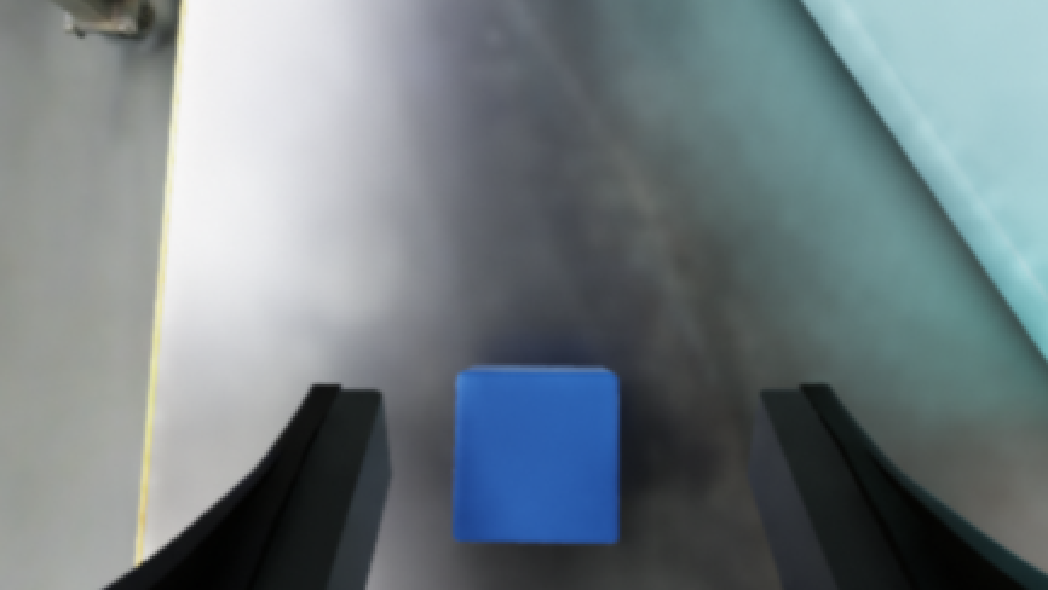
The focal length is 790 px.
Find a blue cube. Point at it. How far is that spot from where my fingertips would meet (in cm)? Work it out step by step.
Where the fingertips would meet: at (568, 402), depth ≈ 15.5 cm
Blue cube: at (509, 450), depth ≈ 16.1 cm
Forward = object depth - fingertip depth = 16.1 - 15.5 = 0.6 cm
Right of the fingertips ≈ -1.2 cm
Down from the fingertips ≈ 1.1 cm
Straight-line distance = sqrt(forward^2 + right^2 + down^2) = sqrt(0.6^2 + (-1.2)^2 + 1.1^2) = 1.7 cm
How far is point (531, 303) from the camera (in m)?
0.200
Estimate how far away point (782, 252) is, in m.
0.201
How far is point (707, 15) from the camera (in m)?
0.211
